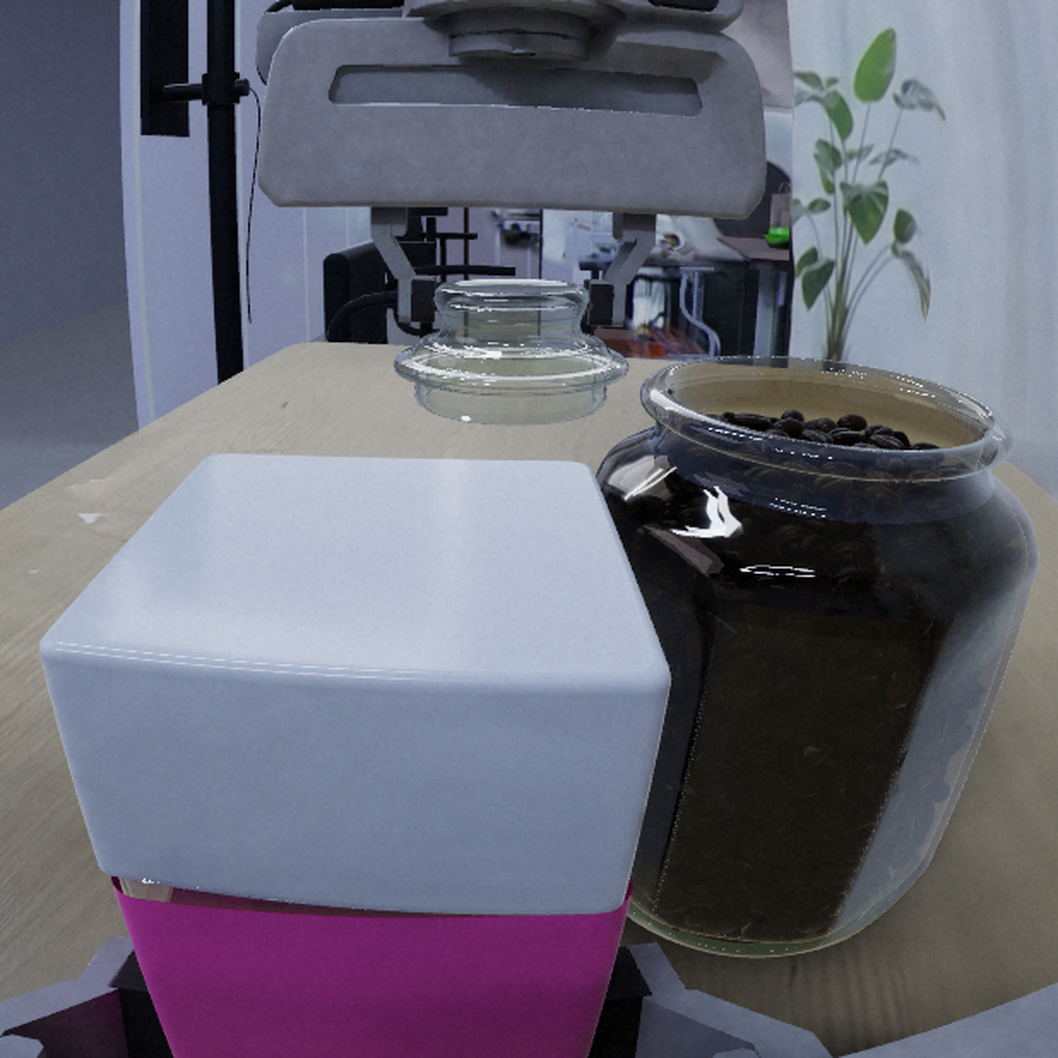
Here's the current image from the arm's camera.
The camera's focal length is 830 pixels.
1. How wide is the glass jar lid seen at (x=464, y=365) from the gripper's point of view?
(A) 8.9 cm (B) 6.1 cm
(A) 8.9 cm
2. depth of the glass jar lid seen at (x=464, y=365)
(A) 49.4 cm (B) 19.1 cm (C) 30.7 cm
(C) 30.7 cm
